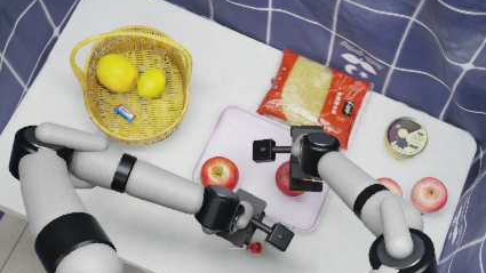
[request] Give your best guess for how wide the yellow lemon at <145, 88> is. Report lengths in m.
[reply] 0.06
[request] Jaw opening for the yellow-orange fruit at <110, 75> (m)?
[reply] 0.09
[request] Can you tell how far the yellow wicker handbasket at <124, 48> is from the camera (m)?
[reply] 1.42
